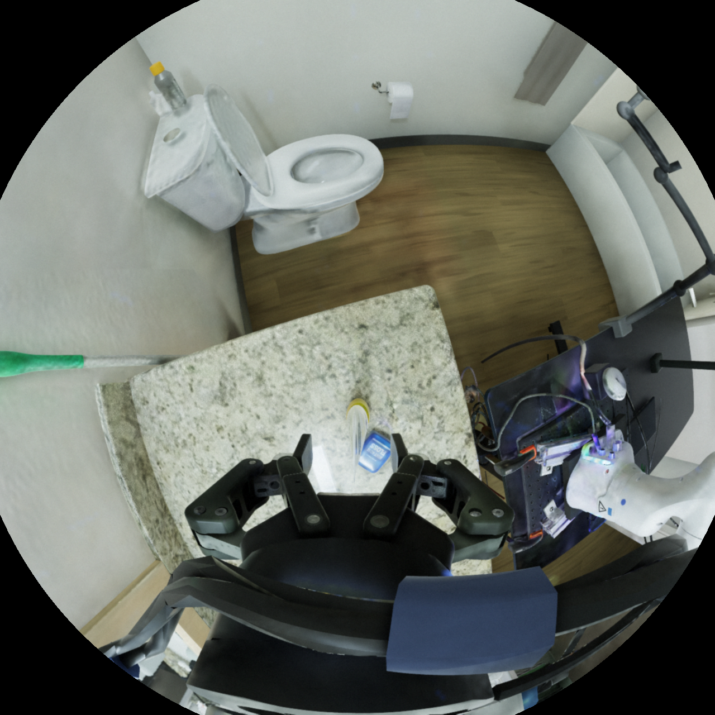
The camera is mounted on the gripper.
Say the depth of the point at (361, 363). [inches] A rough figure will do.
15
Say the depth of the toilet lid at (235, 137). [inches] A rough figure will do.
21
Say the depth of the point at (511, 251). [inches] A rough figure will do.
50
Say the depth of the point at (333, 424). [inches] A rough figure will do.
15
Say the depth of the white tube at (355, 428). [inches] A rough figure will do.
9
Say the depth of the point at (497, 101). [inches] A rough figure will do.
35
